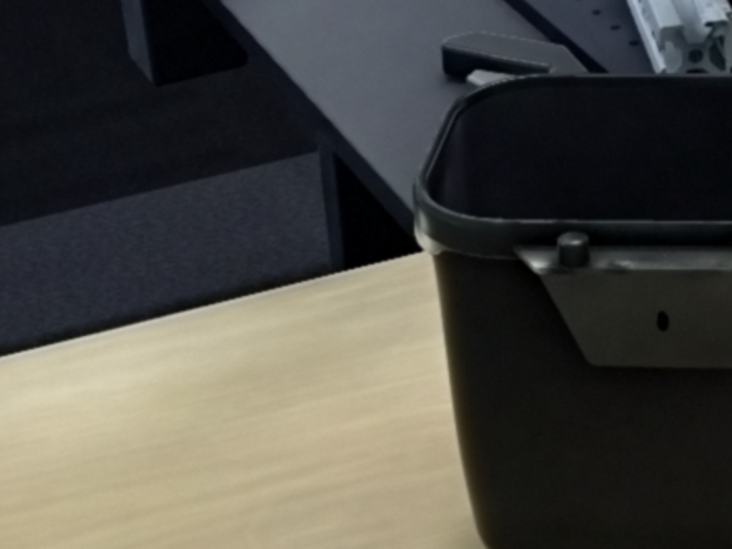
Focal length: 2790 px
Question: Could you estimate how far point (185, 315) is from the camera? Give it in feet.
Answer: 4.2

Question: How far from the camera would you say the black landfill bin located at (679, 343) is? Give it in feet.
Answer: 3.1

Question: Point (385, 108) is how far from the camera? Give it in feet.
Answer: 5.1

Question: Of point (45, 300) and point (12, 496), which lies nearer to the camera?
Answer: point (12, 496)

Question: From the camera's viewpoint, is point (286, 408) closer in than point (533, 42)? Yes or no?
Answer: Yes

